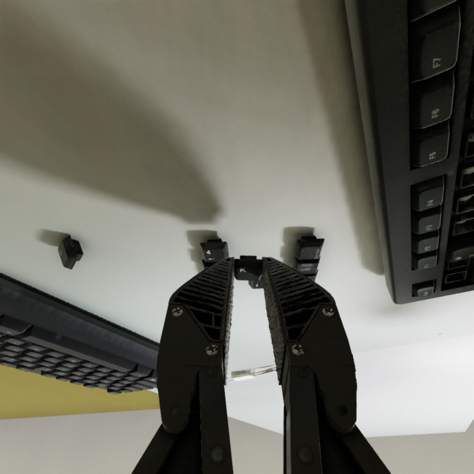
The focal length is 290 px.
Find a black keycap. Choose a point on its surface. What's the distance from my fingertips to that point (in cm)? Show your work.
Where the fingertips would meet: pixel (248, 261), depth ≈ 17.6 cm
Black keycap: pixel (304, 244), depth ≈ 18.7 cm
Ahead = object depth - fingertip depth = 18.7 - 17.6 = 1.1 cm
Right of the fingertips ≈ 3.7 cm
Down from the fingertips ≈ -1.0 cm
Straight-line distance = sqrt(ahead^2 + right^2 + down^2) = sqrt(1.1^2 + 3.7^2 + (-1.0)^2) = 4.0 cm
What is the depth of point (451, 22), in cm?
8.3
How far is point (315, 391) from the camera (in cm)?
9.9
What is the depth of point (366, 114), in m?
0.112
